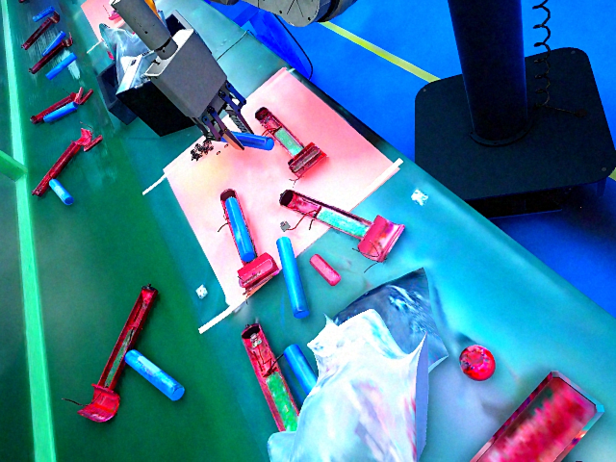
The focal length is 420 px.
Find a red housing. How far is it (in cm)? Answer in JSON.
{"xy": [69, 152], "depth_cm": 126.1}
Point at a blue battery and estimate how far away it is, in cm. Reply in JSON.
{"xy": [259, 143], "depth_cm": 76.0}
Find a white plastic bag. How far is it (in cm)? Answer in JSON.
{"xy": [379, 394], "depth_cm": 44.7}
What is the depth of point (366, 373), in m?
0.458
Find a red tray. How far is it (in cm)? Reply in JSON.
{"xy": [535, 432], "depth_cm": 43.7}
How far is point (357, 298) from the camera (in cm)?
60.0
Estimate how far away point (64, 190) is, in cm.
114.3
